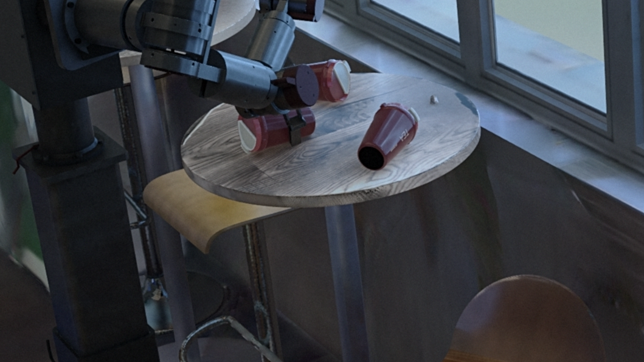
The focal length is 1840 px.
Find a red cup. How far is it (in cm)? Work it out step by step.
Position in the image: (387, 130)
Edges: (369, 126), (398, 153)
Size in the image = sqrt((398 - 369)^2 + (153 - 126)^2) = 40 px
Real size: about 7.7 cm
Depth = focal length * real size / size in the image = 1840 * 7.7 / 40 = 354.2 cm
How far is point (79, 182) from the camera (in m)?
3.329
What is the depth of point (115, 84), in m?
3.226
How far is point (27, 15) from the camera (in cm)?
309.8
